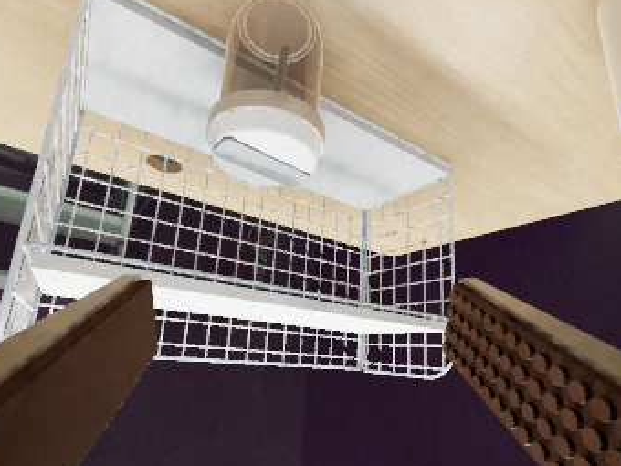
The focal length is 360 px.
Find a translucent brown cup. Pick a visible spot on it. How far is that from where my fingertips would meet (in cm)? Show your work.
Where the fingertips would meet: at (300, 301), depth ≈ 10.5 cm
Translucent brown cup: at (276, 61), depth ≈ 22.5 cm
Forward = object depth − fingertip depth = 22.5 − 10.5 = 12.0 cm
Right of the fingertips ≈ -1.3 cm
Down from the fingertips ≈ -14.0 cm
Total distance = √(forward² + right² + down²) = √(12.0² + (-1.3)² + (-14.0)²) = 18.5 cm
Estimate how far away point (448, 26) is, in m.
0.262
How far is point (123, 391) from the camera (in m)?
0.074
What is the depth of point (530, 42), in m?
0.270
